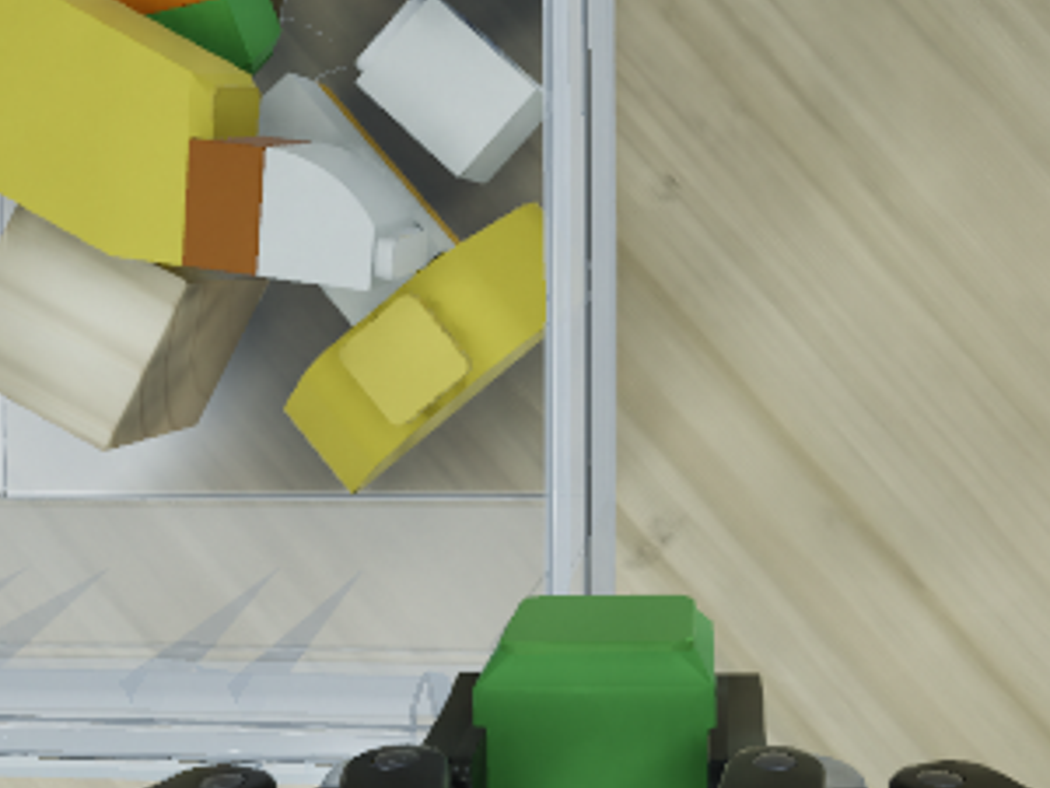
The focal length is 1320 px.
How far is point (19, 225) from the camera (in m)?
0.34
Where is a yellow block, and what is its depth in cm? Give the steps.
Pixel: (103, 169)
Endpoints: (123, 258), (230, 63)
Apparent size = sqrt((230 - 123)^2 + (258 - 63)^2) = 222 px
Real size: about 5.7 cm
Distance = focal length * real size / apparent size = 1320 * 5.7 / 222 = 33.9 cm
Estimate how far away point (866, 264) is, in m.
0.38
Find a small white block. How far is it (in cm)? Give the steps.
Pixel: (439, 64)
Endpoints: (385, 27), (517, 149)
Apparent size = sqrt((517 - 385)^2 + (149 - 27)^2) = 180 px
Real size: about 5.0 cm
Distance = focal length * real size / apparent size = 1320 * 5.0 / 180 = 36.7 cm
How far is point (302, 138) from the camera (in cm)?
35.7
